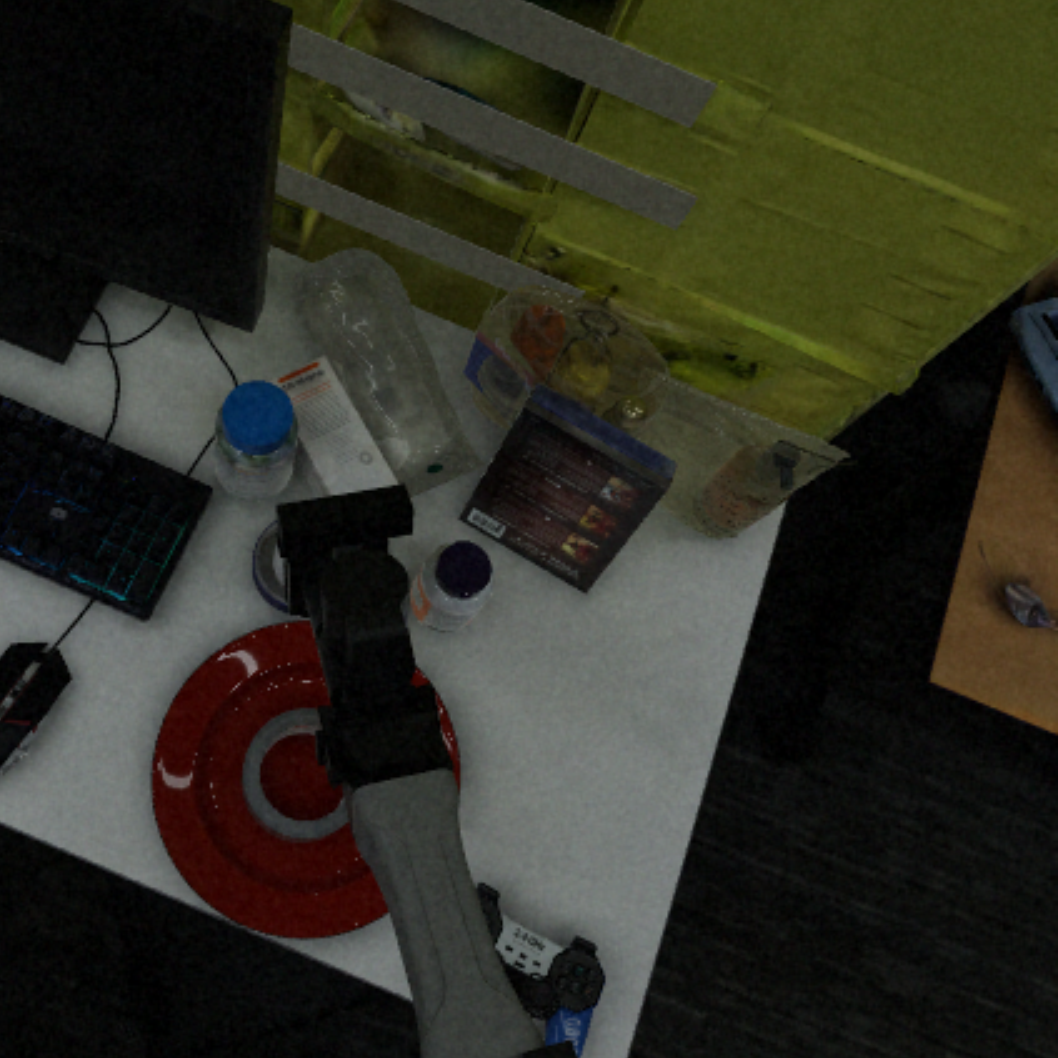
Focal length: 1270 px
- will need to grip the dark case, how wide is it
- about 137 mm
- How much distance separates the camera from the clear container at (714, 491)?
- about 1149 mm
